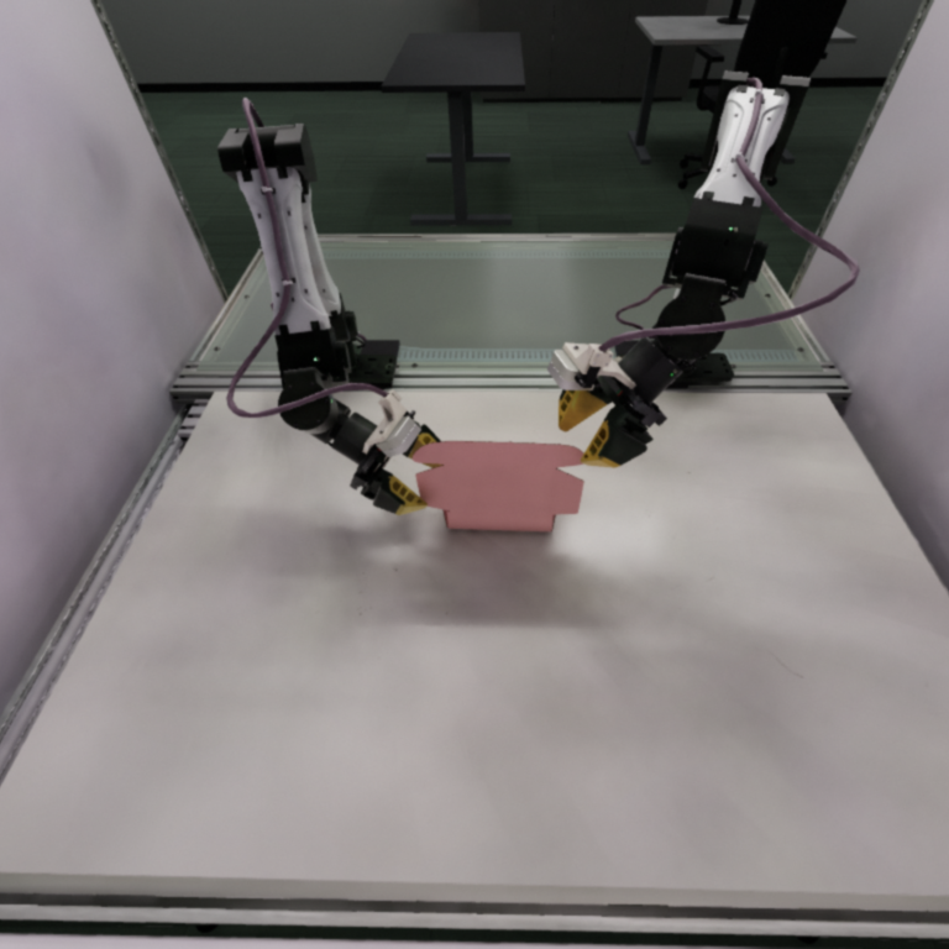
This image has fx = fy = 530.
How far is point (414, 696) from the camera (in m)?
0.606
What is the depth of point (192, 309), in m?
1.040
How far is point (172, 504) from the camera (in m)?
0.790
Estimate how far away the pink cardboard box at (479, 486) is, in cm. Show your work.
Real size ≈ 21.2 cm
Edge pixels: (417, 486), (582, 486)
Size in the image = 582 − 417 = 165 px
Depth = focal length × real size / size in the image = 530 × 21.2 / 165 = 68.1 cm
